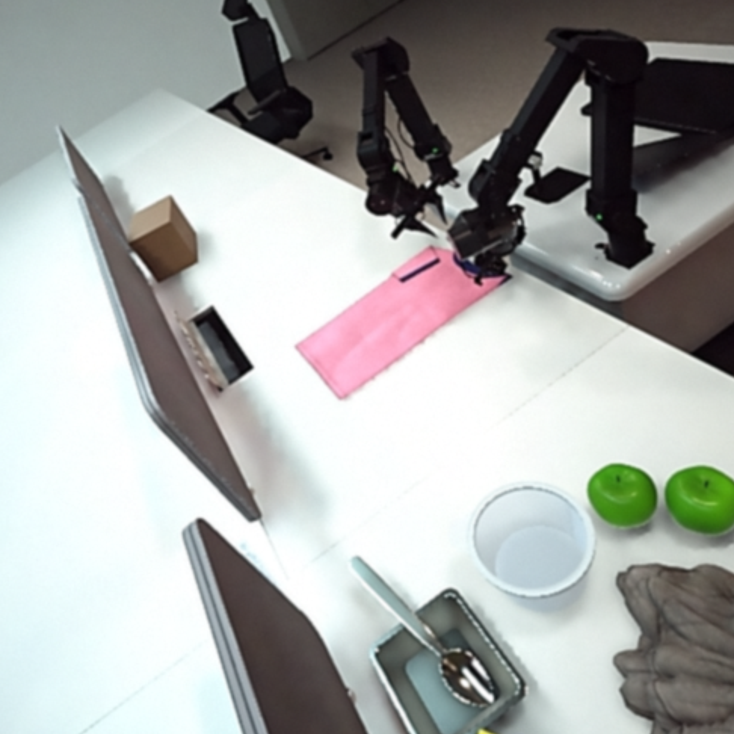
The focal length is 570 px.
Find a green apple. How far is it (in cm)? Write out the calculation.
Position in the image: (704, 503)
Endpoints: (704, 465), (704, 534)
Span in pixels = 534 - 465 = 69 px
Real span ≈ 8.0 cm
Distance from the camera = focal length × real span / span in pixels = 570 × 8.0 / 69 = 66.1 cm
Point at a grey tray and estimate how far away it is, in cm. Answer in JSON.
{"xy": [456, 626], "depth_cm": 73.9}
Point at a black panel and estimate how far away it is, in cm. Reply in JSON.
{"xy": [686, 89], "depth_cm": 134.8}
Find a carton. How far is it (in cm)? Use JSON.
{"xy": [160, 254], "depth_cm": 180.7}
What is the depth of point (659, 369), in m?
0.89
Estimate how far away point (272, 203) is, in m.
1.94
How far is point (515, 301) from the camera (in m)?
1.12
